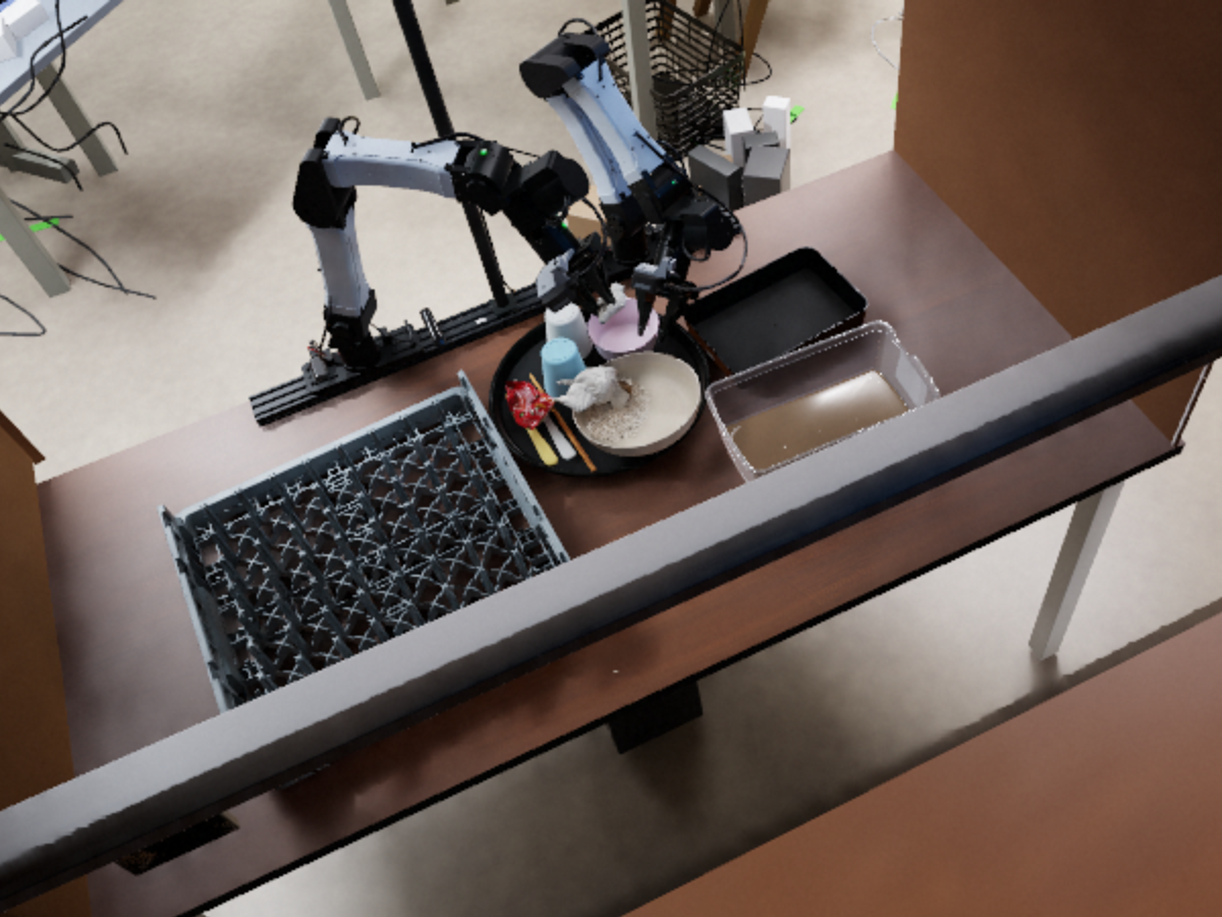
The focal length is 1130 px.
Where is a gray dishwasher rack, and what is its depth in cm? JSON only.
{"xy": [233, 504], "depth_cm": 175.5}
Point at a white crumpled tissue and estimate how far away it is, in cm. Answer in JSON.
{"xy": [607, 388], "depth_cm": 177.0}
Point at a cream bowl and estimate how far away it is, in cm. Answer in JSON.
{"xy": [662, 384], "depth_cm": 182.8}
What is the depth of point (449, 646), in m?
1.166
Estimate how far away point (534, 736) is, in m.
1.513
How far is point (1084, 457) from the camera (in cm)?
169.2
